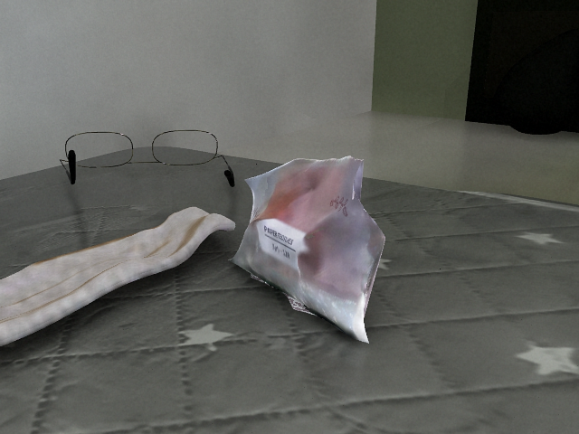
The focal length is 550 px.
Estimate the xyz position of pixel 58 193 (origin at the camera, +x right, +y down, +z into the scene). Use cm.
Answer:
(-19.3, -1.9, 46.0)

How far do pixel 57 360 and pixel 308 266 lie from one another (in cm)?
11.8

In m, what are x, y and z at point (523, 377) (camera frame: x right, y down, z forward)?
(0.095, 0.065, 0.224)

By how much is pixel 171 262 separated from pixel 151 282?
1.5cm

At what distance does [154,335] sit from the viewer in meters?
0.253

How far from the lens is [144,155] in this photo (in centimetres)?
58.9

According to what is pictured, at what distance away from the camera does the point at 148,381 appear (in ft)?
0.727

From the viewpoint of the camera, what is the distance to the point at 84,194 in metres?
0.458

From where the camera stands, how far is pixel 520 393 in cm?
21.4

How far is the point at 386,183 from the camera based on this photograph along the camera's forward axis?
1.612 ft

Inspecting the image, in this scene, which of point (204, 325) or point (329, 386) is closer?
point (329, 386)

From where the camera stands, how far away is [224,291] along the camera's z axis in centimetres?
29.5

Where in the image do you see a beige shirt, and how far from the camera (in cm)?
(96, 265), 31.2 cm

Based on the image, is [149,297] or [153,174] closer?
[149,297]

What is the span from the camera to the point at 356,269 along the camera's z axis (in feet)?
0.805

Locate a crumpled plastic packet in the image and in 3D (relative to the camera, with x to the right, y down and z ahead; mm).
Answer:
(338, 250), at (23, 15, 254)

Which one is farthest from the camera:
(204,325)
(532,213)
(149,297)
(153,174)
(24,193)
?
(153,174)

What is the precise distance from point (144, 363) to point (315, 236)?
9.5 centimetres

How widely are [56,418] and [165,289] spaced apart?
4.06 inches

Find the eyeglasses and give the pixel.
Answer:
[109, 146]
